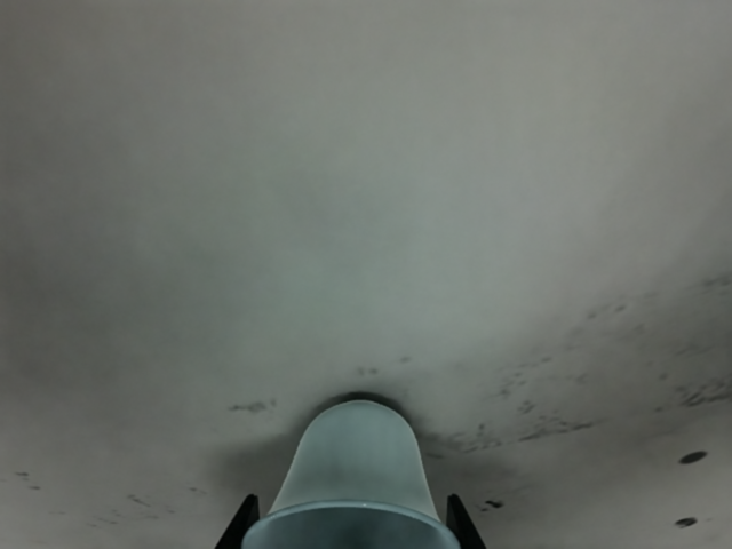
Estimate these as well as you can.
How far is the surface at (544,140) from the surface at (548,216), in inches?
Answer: Approx. 0.8 inches.
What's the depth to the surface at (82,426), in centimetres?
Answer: Approx. 12.7 centimetres.
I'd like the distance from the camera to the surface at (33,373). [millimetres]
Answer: Approx. 113 millimetres.
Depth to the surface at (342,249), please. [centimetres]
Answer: Approx. 9.1 centimetres.
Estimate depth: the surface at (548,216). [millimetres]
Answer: Approx. 87 millimetres.
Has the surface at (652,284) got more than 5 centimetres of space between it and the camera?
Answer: Yes.
